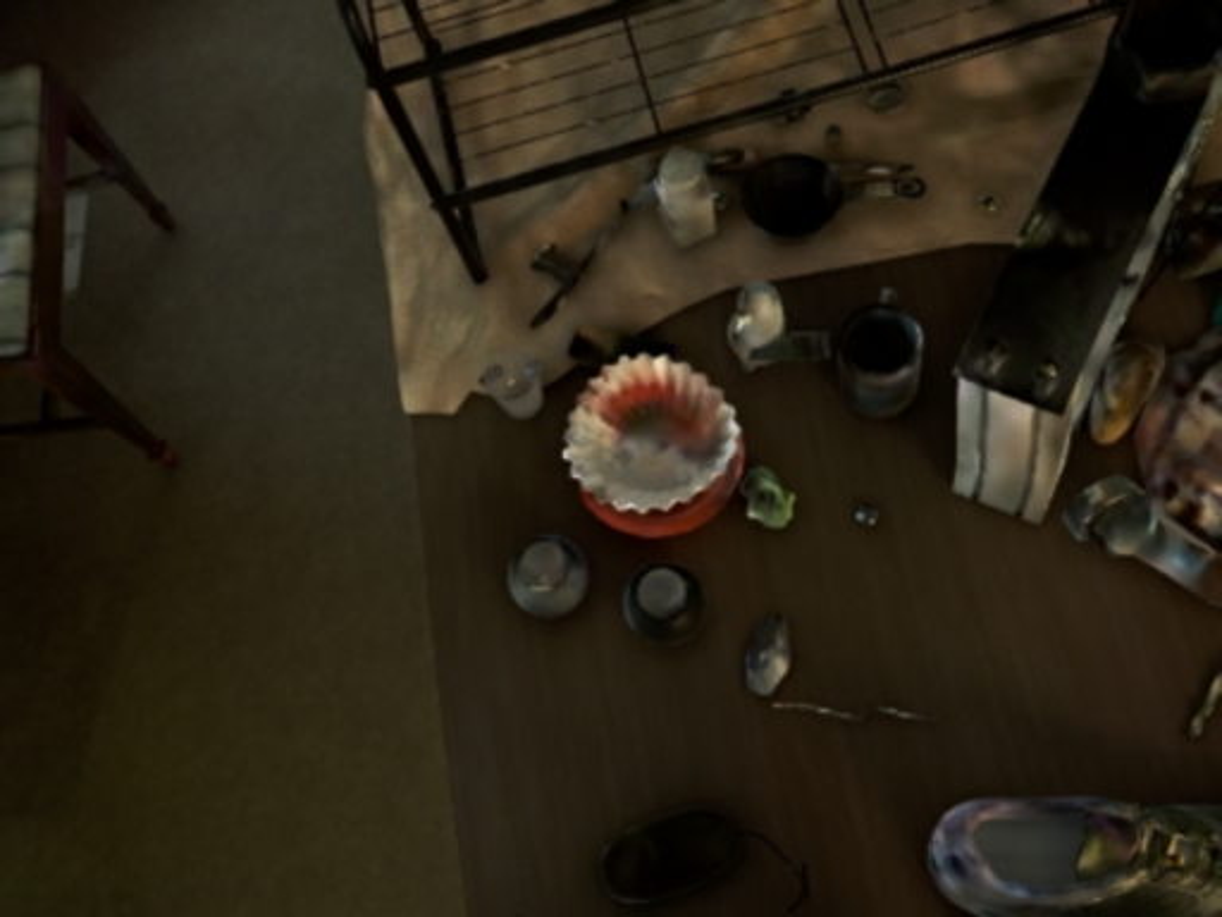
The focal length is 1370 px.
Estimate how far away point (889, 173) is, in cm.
131.7
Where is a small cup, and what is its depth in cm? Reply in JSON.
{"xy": [504, 373], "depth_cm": 127.0}
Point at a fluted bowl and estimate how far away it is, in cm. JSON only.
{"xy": [624, 454], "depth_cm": 123.1}
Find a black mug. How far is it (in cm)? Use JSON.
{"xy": [877, 383], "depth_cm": 115.6}
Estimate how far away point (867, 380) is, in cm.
115.7
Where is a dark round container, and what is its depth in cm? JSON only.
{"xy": [681, 622], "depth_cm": 113.3}
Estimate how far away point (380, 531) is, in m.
2.11
